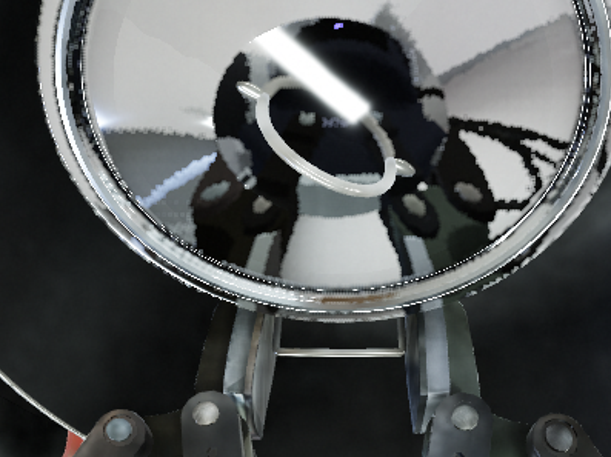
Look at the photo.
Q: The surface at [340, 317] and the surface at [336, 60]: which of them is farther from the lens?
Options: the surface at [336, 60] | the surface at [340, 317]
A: the surface at [340, 317]
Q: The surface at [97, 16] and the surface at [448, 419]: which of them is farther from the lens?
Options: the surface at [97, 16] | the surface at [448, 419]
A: the surface at [448, 419]
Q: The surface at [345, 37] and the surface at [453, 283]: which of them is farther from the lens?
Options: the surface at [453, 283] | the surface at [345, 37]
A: the surface at [453, 283]
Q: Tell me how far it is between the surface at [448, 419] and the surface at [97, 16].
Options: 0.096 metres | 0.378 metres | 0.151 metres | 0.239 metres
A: 0.096 metres
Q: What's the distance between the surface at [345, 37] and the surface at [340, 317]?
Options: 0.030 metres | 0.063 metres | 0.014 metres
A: 0.063 metres
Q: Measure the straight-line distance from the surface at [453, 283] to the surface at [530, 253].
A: 0.017 metres
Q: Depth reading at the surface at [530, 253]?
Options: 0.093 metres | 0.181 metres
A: 0.093 metres
